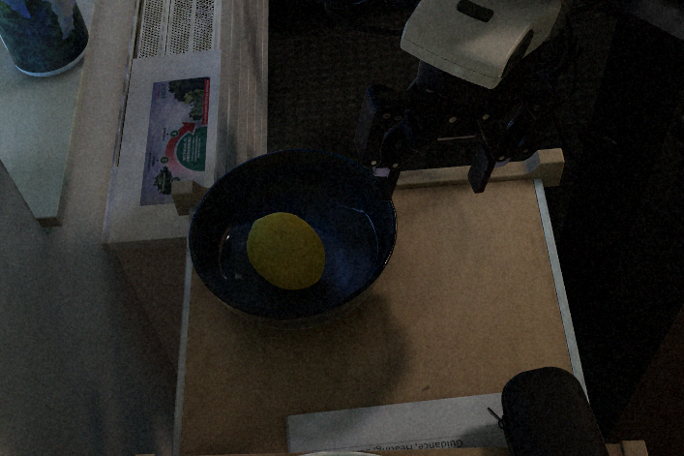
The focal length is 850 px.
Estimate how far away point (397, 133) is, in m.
0.650
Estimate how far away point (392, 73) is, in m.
1.898
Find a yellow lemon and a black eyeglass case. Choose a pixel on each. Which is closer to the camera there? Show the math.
Yellow lemon: at (293, 258), depth ≈ 74.5 cm
Black eyeglass case: at (535, 416), depth ≈ 62.6 cm
Compare the depths: 62.6 < 74.5
Answer: black eyeglass case
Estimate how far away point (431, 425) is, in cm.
70.7
